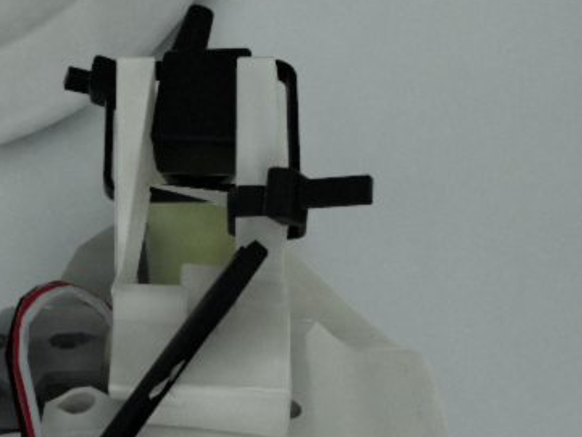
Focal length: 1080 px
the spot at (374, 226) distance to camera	27.1 cm.
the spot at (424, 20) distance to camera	26.5 cm.
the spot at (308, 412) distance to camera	12.9 cm.
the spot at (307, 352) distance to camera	14.0 cm.
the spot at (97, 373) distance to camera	13.4 cm.
